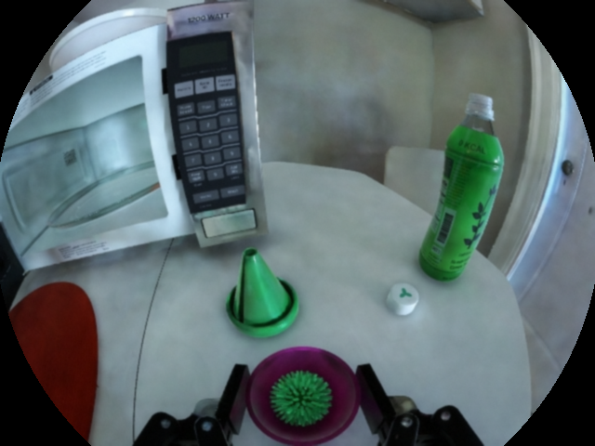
What 3D move, in the hand's own frame, puts the fingertips on the green tea bottle at x=447, y=248?
=> 15.4 cm to the right; 4.5 cm up; 8.5 cm forward
Which way to the green funnel from the tool tip, left or right?
=> left
To get the tool pointing straight at the white bottle cap, which way do I go and by how much?
=> 9.7 cm to the right; 0.3 cm up
How far ahead of the fingertips is the green funnel, measured along the gripper's pointing direction?
=> 6.3 cm
Compute the up-down displacement of the green funnel from the gripper's pointing axis in the gripper's own frame.
=> 1.1 cm up
